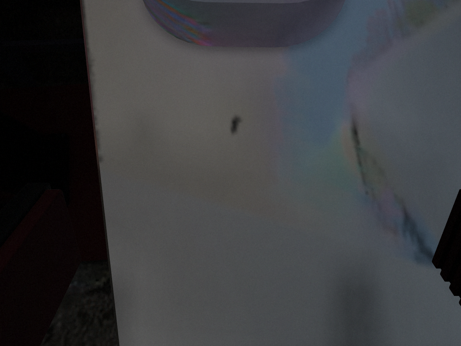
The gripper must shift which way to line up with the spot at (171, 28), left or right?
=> left
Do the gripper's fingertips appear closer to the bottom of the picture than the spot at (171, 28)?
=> yes
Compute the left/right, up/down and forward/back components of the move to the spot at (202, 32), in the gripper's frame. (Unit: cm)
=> left 1.8; up 2.6; forward 7.9
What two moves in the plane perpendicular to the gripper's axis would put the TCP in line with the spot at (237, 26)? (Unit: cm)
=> left 0.4; up 2.9
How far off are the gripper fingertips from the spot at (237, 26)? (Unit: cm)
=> 8.0
